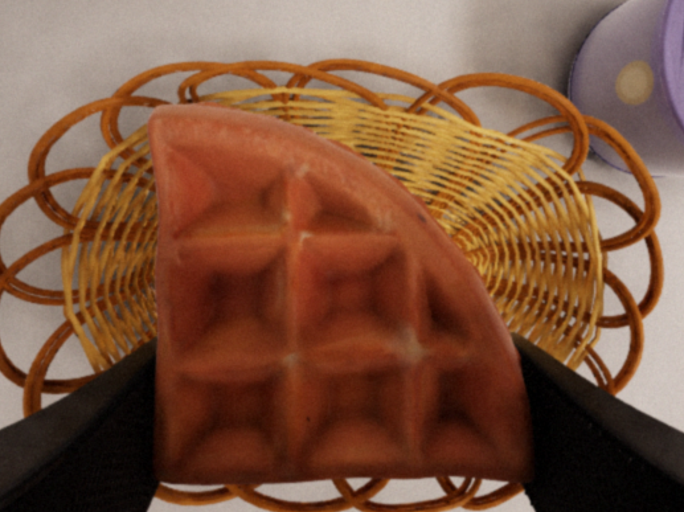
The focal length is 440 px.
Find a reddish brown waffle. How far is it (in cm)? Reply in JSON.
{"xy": [359, 287], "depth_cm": 9.5}
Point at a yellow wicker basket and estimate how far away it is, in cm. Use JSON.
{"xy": [390, 142], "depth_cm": 13.7}
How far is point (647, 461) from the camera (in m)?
0.062
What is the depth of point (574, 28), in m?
0.159
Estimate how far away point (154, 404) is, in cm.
9.1
